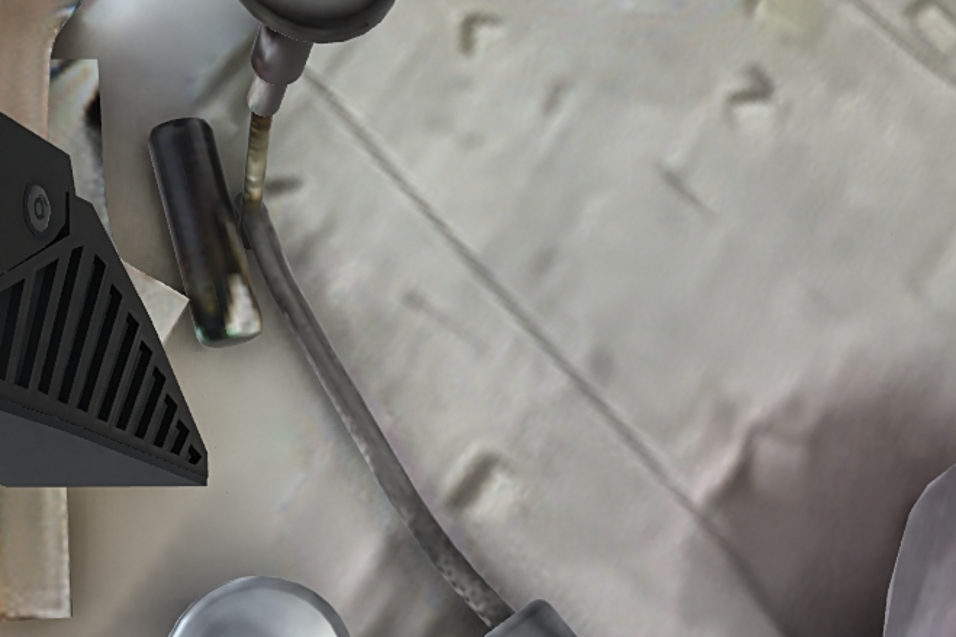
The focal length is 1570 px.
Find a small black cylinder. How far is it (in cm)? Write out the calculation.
Position in the image: (202, 199)
Endpoints: (176, 119), (234, 345)
Size in pixels = √((234 - 176)² + (345 - 119)²) = 233 px
Real size ≈ 4.5 cm
Depth = focal length · real size / size in pixels = 1570 · 4.5 / 233 = 30.3 cm
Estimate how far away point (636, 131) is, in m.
0.340
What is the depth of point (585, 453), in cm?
32.6
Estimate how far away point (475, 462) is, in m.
0.320
